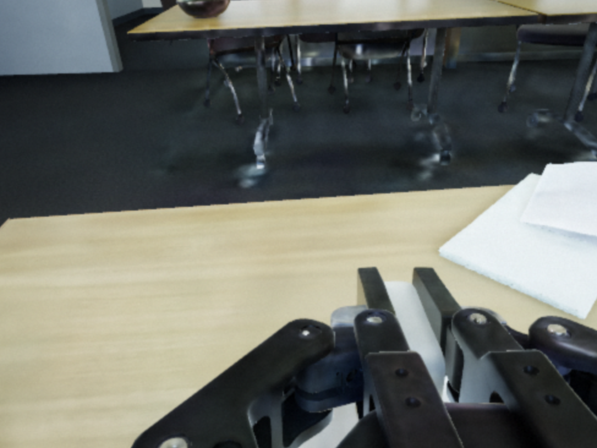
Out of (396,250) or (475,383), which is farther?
(396,250)

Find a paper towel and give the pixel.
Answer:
[526,247]

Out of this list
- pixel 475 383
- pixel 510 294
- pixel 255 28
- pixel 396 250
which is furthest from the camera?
pixel 255 28

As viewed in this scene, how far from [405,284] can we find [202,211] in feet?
1.124

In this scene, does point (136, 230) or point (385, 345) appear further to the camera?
point (136, 230)

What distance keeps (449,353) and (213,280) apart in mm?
271

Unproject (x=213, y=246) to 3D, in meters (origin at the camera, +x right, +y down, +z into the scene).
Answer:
(-0.080, 0.021, 0.418)

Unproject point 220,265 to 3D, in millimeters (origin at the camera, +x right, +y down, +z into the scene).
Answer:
(-68, 36, 394)

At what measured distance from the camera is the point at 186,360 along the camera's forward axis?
0.305 metres

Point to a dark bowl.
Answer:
(203, 5)

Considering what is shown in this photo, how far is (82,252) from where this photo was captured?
41.7cm

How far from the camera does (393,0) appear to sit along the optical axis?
1.874 metres

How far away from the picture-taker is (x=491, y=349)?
0.109 m

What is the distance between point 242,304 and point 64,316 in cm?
13.8

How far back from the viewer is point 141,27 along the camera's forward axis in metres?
1.518

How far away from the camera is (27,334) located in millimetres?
330

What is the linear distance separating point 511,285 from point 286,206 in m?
0.228

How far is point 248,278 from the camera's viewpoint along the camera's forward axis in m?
0.377

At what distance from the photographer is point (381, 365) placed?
9.6cm
